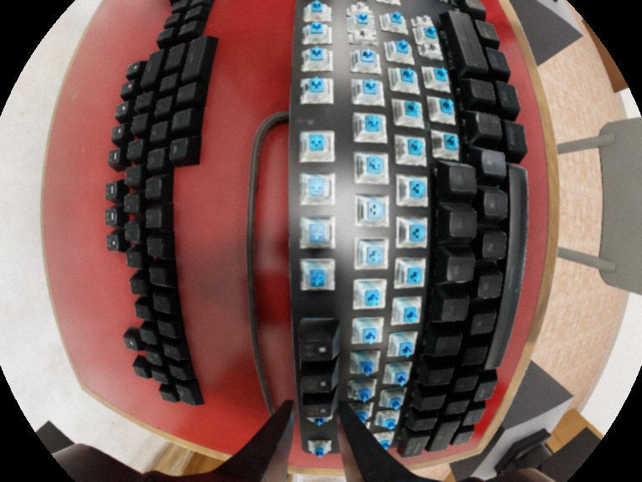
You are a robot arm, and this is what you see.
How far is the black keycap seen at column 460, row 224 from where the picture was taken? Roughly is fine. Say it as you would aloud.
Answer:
Three inches.
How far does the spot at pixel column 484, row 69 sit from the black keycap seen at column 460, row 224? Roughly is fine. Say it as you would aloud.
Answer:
Three inches.
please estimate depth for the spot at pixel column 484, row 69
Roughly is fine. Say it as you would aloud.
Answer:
Three inches.
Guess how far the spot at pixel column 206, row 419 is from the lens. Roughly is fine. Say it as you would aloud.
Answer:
Six inches.
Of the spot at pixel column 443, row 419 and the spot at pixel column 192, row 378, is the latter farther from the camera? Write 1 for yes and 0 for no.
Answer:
1
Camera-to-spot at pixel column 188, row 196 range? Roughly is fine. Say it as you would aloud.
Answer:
Five inches.
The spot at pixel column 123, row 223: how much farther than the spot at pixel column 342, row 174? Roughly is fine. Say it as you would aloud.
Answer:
One inch.
